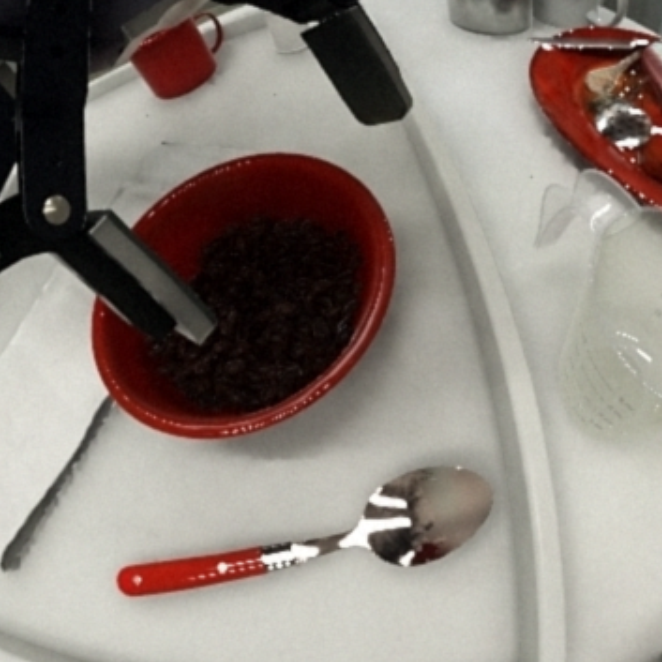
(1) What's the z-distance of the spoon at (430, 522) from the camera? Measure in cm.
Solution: In camera coordinates, the spoon at (430, 522) has a depth of 17.9 cm.
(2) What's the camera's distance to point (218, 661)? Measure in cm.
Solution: From the lens, point (218, 661) is about 16.9 cm away.
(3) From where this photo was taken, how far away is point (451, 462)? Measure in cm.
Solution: In this image, the depth of point (451, 462) is roughly 19.6 cm.
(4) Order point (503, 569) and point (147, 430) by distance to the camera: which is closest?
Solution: Between point (503, 569) and point (147, 430), the lens is nearest to point (503, 569).
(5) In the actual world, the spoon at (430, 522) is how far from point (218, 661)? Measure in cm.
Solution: The 3D distance between the spoon at (430, 522) and point (218, 661) comes to 12.4 cm.
